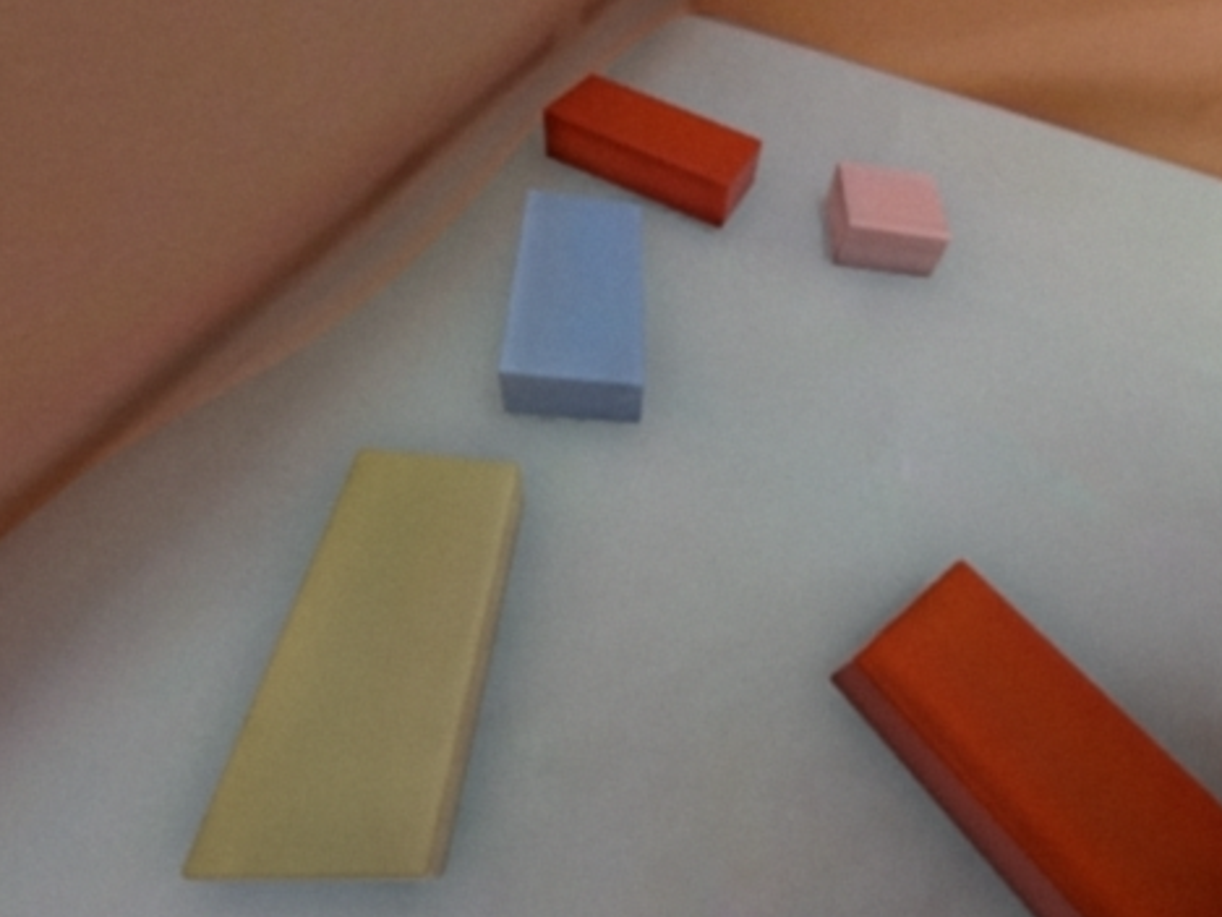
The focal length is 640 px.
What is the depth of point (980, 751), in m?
0.095
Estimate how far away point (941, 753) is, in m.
0.094
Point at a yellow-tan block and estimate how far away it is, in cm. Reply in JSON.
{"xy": [348, 672], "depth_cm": 8.7}
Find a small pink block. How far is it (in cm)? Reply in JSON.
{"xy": [912, 233], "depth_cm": 17.3}
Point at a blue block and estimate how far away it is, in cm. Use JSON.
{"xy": [596, 374], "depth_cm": 12.4}
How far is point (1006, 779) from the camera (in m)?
0.093
